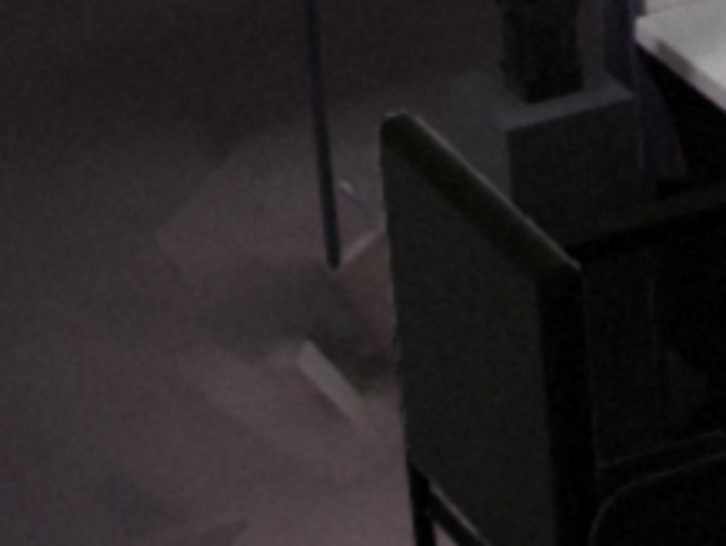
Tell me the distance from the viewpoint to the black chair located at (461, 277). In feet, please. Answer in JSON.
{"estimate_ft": 13.1}
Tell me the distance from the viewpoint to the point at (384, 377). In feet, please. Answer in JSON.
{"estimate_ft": 18.0}
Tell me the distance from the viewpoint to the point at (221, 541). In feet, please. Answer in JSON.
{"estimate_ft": 17.0}
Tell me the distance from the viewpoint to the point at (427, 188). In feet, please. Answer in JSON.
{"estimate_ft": 13.2}
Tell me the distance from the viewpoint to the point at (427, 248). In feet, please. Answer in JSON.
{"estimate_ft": 13.3}
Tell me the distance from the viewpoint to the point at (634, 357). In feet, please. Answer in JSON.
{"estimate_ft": 14.8}
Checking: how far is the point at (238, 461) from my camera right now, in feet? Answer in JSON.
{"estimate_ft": 17.5}
